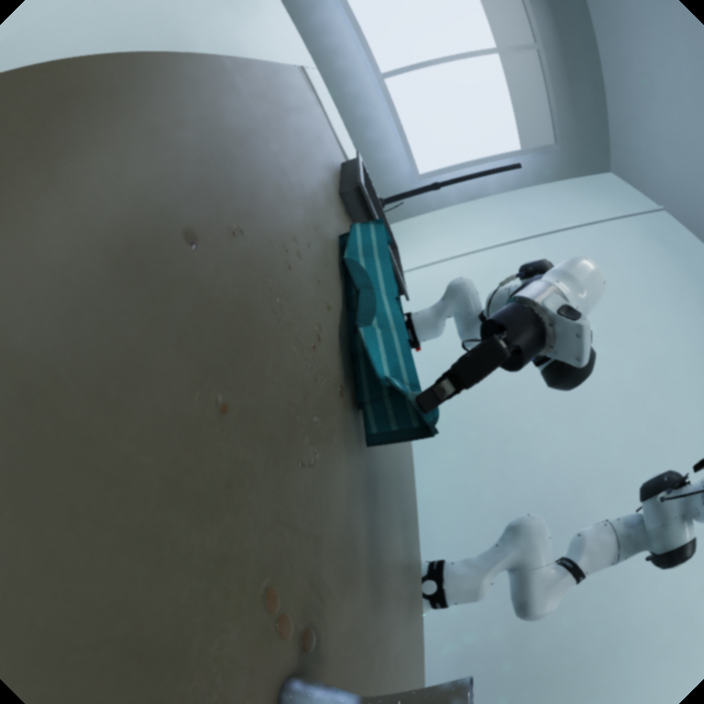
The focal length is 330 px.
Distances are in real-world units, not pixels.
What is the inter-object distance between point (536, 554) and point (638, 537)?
9.40 inches

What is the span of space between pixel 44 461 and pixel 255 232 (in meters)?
0.25

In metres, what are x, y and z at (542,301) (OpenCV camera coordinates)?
(0.226, -0.060, 0.346)

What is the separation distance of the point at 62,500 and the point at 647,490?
0.83 m

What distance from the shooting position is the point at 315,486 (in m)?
0.27

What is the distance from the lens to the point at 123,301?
133 mm

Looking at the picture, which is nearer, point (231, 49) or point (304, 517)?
point (304, 517)

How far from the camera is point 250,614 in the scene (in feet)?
0.47

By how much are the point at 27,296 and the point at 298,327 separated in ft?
0.82

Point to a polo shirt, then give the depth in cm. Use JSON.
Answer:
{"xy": [394, 361], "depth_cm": 40.1}

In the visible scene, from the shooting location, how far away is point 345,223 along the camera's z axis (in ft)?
2.18

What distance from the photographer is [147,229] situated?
6.10 inches

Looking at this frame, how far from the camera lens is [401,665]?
311 millimetres

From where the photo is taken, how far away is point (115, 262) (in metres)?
0.13

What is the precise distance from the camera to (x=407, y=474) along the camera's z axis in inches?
24.24

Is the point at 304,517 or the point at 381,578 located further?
the point at 381,578

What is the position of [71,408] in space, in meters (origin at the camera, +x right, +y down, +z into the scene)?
(-0.110, 0.022, 0.096)

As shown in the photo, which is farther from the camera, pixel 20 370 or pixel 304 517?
pixel 304 517
